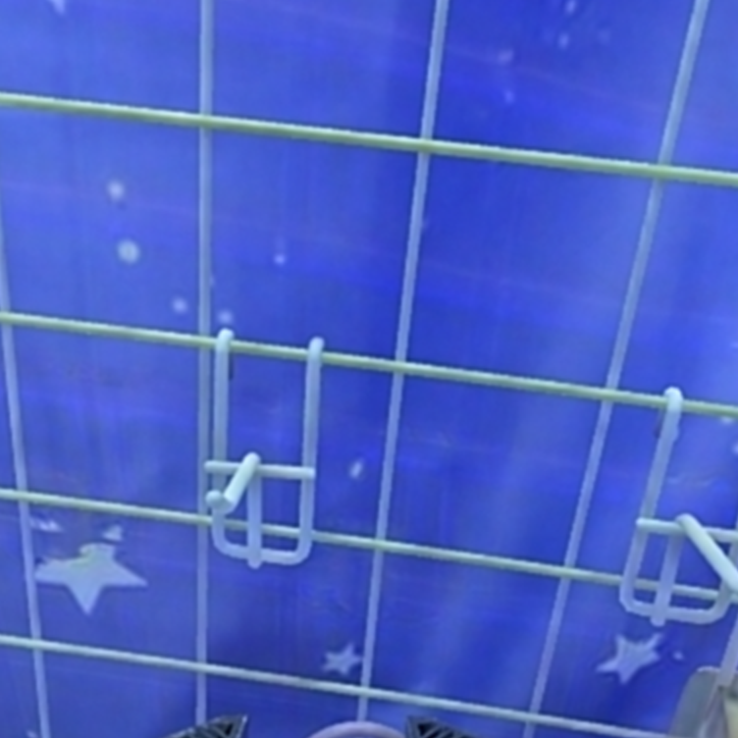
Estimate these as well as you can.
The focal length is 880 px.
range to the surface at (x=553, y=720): 24.0 centimeters.
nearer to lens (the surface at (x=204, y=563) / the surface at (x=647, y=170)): The surface at (x=647, y=170).
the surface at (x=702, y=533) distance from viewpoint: 20.2 centimeters.
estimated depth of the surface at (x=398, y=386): 21.9 centimeters.
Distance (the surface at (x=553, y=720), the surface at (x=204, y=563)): 11.0 centimeters.
